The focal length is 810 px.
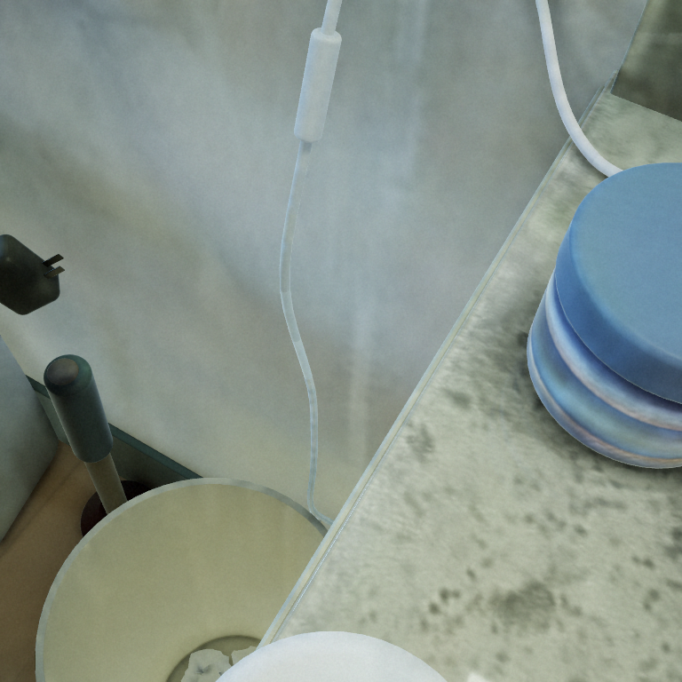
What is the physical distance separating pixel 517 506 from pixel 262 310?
1.405 feet

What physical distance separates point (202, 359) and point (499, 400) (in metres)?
0.54

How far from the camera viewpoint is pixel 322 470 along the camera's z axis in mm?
802

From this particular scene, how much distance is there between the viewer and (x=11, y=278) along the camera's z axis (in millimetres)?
579

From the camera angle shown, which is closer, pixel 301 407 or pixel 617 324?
pixel 617 324

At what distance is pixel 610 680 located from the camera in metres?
0.20

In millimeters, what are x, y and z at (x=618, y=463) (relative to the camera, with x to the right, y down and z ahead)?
(79, 35, 233)

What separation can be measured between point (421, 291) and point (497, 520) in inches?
11.85

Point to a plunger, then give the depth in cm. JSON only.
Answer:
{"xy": [85, 444], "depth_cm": 84.2}

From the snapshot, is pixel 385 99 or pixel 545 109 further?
pixel 385 99

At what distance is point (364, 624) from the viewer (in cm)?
20.4

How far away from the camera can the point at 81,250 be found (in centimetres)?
71.9

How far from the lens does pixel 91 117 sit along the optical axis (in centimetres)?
55.7

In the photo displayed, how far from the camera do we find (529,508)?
0.22 meters

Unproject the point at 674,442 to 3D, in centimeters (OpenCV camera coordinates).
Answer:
(8.8, 2.7, 21.5)

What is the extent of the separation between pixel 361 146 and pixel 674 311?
0.905 feet

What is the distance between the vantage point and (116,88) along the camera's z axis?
519mm

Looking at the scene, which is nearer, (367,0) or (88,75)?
(367,0)
